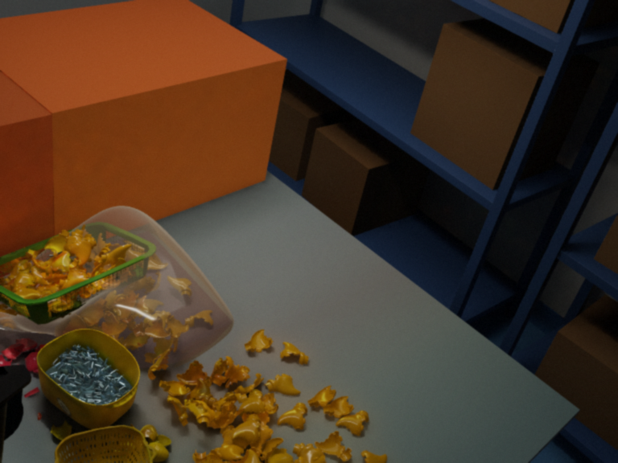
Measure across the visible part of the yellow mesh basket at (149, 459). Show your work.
Physical span: about 16.3 cm
Edges: (58, 444), (148, 444)
Span in pixels = 148 - 58 = 90 px
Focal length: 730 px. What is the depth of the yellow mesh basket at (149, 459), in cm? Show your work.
Depth = focal length * physical span / span in pixels = 730 * 16.3 / 90 = 132.2 cm
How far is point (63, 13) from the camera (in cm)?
206.4
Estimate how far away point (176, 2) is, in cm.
228.3
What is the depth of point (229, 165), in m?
2.174
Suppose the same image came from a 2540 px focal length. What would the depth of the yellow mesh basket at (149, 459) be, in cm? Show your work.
Depth = focal length * physical span / span in pixels = 2540 * 16.3 / 90 = 460.0 cm
